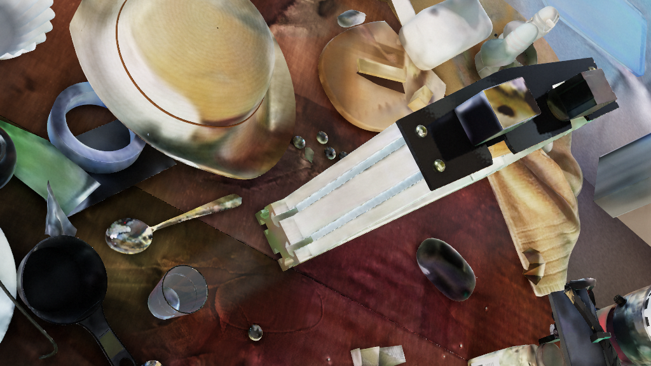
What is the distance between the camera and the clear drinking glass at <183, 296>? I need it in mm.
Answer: 819
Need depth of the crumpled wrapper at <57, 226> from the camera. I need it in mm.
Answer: 745
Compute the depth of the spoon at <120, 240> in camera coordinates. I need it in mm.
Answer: 816
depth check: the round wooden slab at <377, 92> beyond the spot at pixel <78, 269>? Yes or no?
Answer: Yes
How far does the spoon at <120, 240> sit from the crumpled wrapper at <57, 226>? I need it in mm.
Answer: 85
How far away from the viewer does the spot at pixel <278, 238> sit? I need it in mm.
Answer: 916
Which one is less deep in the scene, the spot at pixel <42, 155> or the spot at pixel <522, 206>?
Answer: spot at pixel <42, 155>
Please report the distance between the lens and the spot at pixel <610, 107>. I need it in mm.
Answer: 1015
